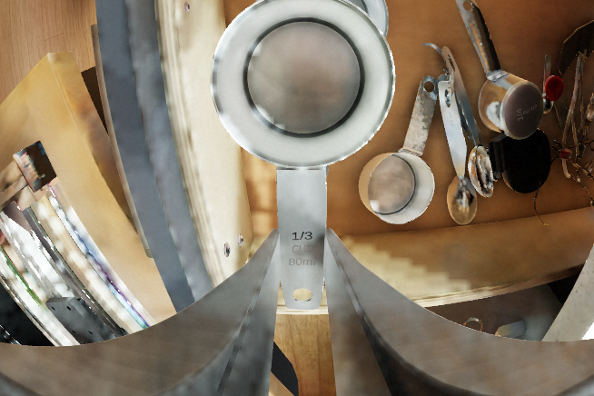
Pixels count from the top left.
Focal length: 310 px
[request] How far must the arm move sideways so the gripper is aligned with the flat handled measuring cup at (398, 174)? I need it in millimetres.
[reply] right 83 mm
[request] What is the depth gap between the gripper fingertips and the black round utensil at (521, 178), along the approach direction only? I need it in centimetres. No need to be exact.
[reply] 9 cm
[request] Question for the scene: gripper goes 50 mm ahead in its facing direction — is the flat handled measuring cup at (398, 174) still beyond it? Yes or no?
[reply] yes
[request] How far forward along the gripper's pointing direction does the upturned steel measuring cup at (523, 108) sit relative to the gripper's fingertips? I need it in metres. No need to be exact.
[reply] 0.10 m
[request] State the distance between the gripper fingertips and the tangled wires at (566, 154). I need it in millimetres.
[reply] 273 mm
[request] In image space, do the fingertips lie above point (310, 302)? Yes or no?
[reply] yes
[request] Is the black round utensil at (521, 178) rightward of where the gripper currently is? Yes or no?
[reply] yes
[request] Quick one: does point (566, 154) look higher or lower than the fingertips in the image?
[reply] higher
